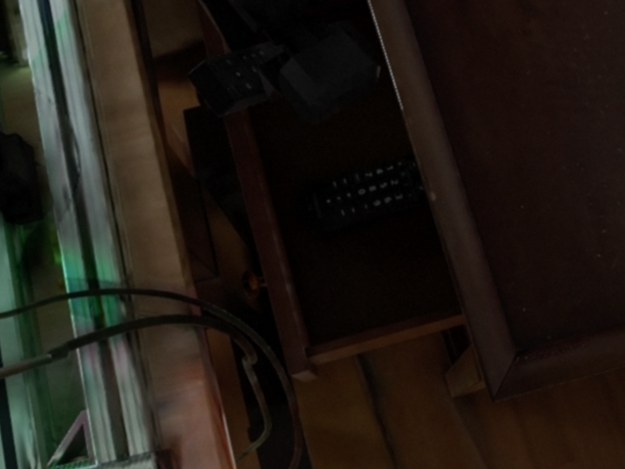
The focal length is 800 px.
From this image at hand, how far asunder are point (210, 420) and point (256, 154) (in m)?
0.28

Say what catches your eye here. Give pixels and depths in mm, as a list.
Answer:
- black remote control (345, 188): 749 mm

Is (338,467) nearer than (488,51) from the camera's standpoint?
No

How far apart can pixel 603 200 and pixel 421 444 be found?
2.276 feet

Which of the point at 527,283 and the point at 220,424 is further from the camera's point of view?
the point at 527,283

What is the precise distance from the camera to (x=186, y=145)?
1.38 m

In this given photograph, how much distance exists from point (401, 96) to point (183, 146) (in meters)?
0.80

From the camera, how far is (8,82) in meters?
0.64

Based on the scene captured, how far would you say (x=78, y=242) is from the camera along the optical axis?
1.842 feet

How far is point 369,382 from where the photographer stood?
4.106 feet

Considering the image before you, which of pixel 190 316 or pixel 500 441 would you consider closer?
pixel 190 316

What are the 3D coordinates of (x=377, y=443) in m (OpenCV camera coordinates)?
(0.100, 0.323, 1.228)

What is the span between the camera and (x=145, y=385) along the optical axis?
557 millimetres

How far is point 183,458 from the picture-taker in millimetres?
557

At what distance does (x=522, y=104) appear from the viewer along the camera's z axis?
0.65 meters

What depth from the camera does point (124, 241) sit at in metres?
0.59

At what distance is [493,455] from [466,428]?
0.06 meters

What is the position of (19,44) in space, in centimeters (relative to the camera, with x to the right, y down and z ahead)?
(-23.3, -15.1, 64.5)
